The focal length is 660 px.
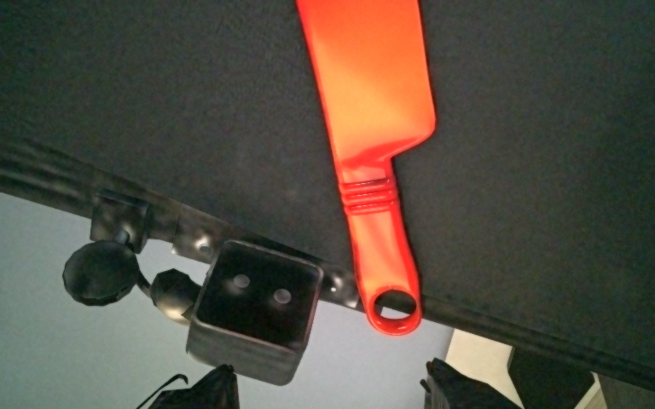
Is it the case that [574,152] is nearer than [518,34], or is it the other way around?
[518,34]

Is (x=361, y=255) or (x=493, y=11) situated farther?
(x=361, y=255)

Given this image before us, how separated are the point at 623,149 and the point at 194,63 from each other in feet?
0.520

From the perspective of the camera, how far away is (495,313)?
0.284 metres

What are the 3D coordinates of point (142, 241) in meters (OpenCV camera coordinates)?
(-0.079, 0.016, 0.283)

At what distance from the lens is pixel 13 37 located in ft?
0.801

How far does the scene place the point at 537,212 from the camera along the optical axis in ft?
0.843

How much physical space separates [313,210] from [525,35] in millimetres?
105

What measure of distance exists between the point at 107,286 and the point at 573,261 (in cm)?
18.5

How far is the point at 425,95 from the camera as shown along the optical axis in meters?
0.234

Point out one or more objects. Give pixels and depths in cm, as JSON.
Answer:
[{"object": "red knife", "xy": [373, 76], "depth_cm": 23.2}]

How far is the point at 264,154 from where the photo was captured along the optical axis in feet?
0.846

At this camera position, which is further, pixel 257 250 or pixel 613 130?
pixel 257 250

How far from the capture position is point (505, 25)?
0.724ft

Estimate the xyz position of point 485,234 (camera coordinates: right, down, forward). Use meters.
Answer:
(0.063, 0.012, 0.265)

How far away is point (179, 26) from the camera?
0.769 ft

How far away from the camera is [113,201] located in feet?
0.894

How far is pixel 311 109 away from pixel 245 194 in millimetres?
48
